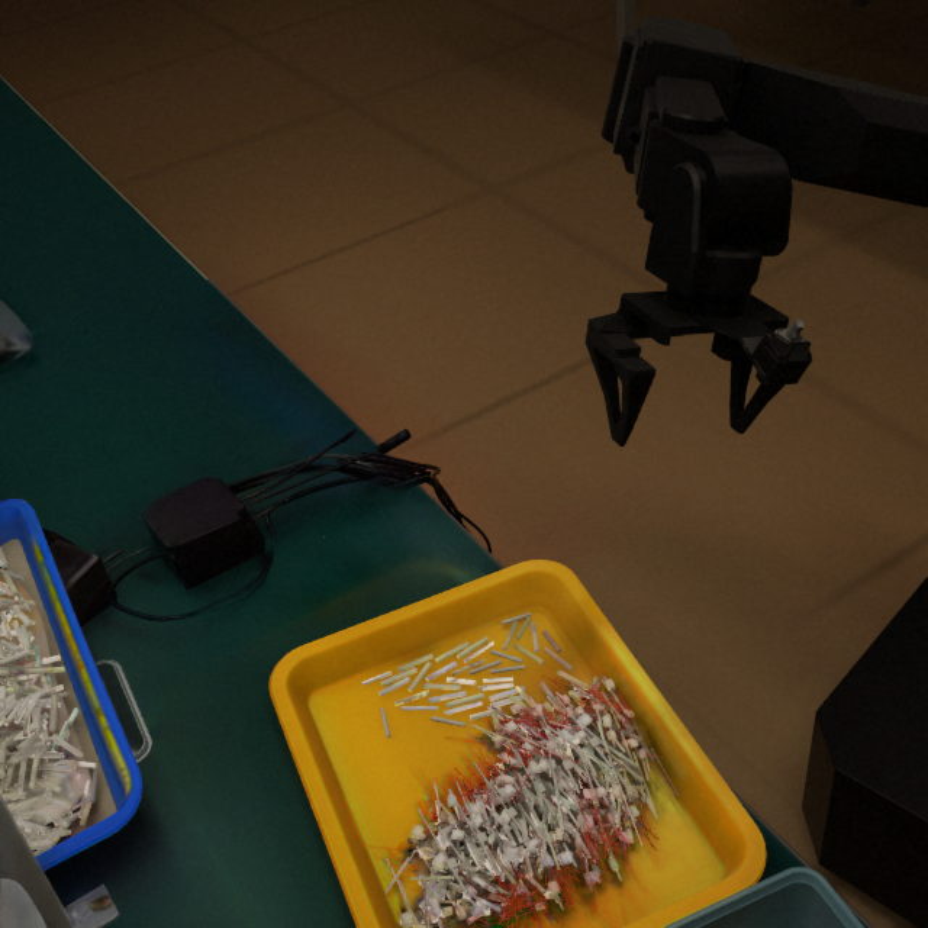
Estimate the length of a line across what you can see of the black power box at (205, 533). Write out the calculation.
Real size ≈ 9.1 cm
Endpoints: (182, 486), (225, 572)
Size in the image = √((225 - 182)² + (572 - 486)²) = 96 px
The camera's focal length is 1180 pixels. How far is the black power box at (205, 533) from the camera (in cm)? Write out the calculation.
Distance from the camera = focal length × real size / size in the image = 1180 × 9.1 / 96 = 111.9 cm
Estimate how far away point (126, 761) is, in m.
0.82
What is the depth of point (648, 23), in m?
0.99
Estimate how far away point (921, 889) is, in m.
1.42
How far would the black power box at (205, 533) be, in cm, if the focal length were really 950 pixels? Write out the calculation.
Distance from the camera = focal length × real size / size in the image = 950 × 9.1 / 96 = 90.1 cm
